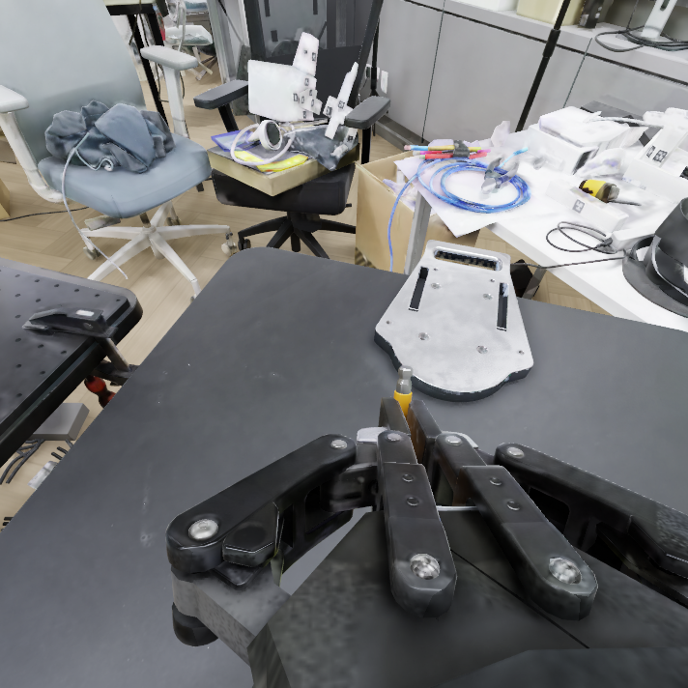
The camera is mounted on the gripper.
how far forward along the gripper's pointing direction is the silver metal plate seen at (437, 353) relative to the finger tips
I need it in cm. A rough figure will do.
27
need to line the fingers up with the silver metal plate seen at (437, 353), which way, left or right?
right
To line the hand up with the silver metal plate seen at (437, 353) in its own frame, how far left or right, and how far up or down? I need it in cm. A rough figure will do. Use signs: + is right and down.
9, 4
